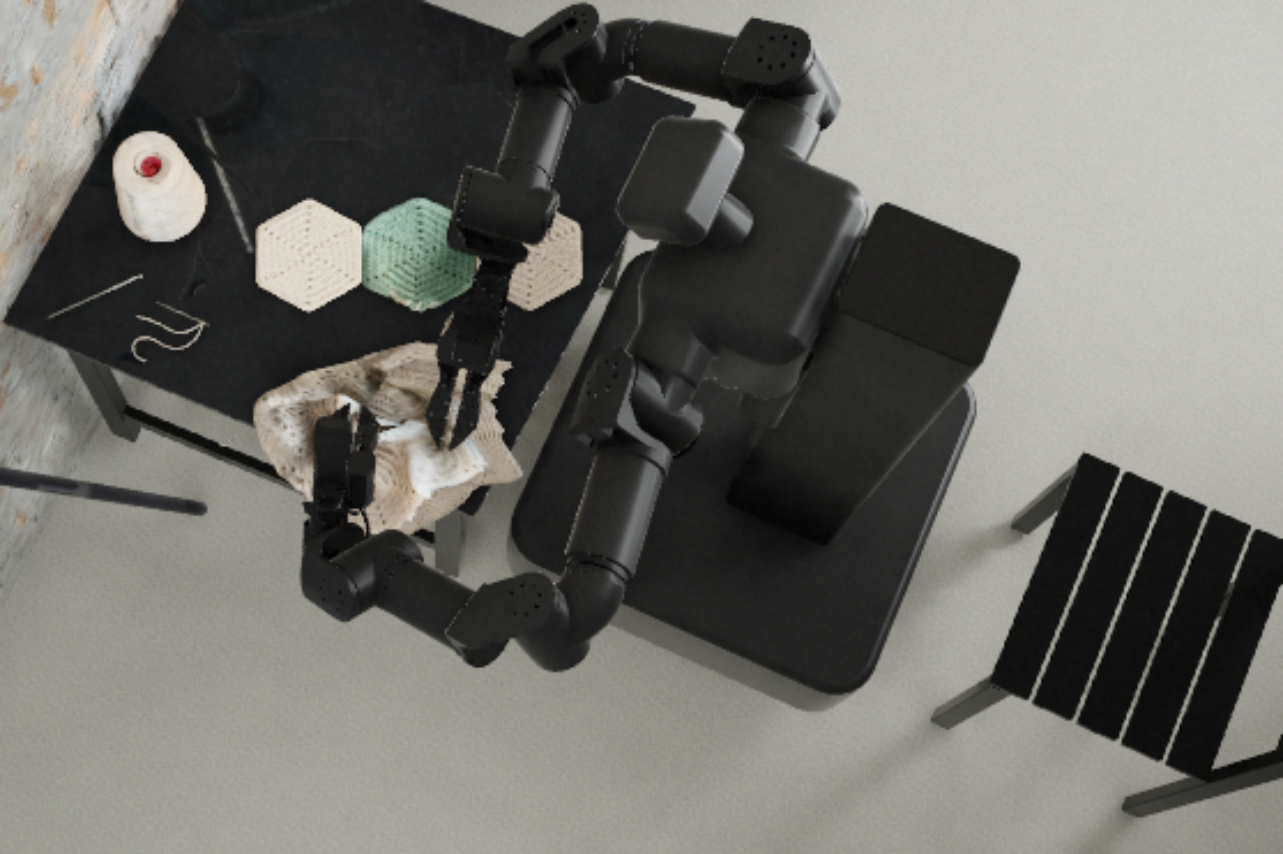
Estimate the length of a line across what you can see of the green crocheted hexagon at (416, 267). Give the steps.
True size ≈ 16.2 cm
Opposite edges: (388, 209), (436, 306)
Apparent size = √((436 - 388)² + (306 - 209)²) = 108 px
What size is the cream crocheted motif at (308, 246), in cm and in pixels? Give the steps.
True size ≈ 16.7 cm
Opposite edges: (308, 200), (308, 310)
Apparent size = 310 - 200 = 110 px
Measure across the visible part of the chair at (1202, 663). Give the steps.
True size ≈ 40.1 cm
Opposite edges: (1202, 534), (1202, 801)
Apparent size = 801 - 534 = 267 px
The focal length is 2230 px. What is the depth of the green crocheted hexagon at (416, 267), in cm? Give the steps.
Depth = focal length × true size / apparent size = 2230 × 16.2 / 108 = 334.5 cm
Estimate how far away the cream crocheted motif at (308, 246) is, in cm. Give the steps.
Depth = focal length × true size / apparent size = 2230 × 16.7 / 110 = 338.6 cm
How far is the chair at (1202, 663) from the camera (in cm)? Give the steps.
Depth = focal length × true size / apparent size = 2230 × 40.1 / 267 = 334.9 cm
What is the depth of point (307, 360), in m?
3.183
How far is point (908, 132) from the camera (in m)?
4.060
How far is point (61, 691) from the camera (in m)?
3.794
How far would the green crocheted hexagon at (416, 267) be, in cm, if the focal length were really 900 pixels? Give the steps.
Depth = focal length × true size / apparent size = 900 × 16.2 / 108 = 135.0 cm
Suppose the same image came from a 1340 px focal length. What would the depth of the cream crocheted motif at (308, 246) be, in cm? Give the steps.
Depth = focal length × true size / apparent size = 1340 × 16.7 / 110 = 203.4 cm
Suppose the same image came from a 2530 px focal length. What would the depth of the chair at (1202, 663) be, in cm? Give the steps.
Depth = focal length × true size / apparent size = 2530 × 40.1 / 267 = 380.0 cm
